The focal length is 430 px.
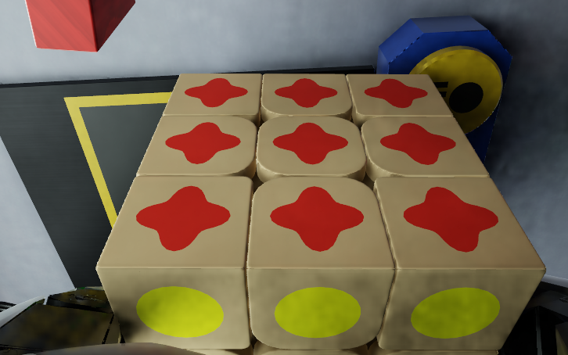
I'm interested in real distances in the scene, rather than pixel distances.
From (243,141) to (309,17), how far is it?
84 millimetres

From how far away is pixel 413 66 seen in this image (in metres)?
0.169

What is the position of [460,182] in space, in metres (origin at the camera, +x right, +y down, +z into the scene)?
(0.043, 0.001, 0.104)

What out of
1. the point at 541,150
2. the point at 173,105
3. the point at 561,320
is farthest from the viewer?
the point at 541,150

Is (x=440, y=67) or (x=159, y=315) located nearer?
(x=159, y=315)

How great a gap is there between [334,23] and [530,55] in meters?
0.088

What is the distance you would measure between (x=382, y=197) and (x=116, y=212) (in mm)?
170

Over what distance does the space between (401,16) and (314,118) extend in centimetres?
8.0

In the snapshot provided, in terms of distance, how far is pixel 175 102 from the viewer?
135 millimetres

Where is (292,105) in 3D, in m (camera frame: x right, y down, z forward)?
(0.003, -0.022, 0.133)

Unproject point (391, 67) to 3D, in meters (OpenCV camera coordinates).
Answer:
(0.042, -0.043, 0.169)

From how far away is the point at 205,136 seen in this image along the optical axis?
0.392ft

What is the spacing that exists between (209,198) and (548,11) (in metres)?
0.165

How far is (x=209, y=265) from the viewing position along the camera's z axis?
0.084 meters

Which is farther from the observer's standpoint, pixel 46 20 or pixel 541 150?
pixel 541 150

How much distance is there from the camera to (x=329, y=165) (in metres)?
0.109

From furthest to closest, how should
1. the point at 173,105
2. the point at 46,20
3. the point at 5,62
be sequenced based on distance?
the point at 5,62, the point at 173,105, the point at 46,20

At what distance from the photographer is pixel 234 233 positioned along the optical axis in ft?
0.297

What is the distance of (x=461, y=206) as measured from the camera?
0.097 meters

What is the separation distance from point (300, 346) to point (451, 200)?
0.159 feet

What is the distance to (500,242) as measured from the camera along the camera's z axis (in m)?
0.089

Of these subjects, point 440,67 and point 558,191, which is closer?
point 440,67

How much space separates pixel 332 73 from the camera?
185 millimetres
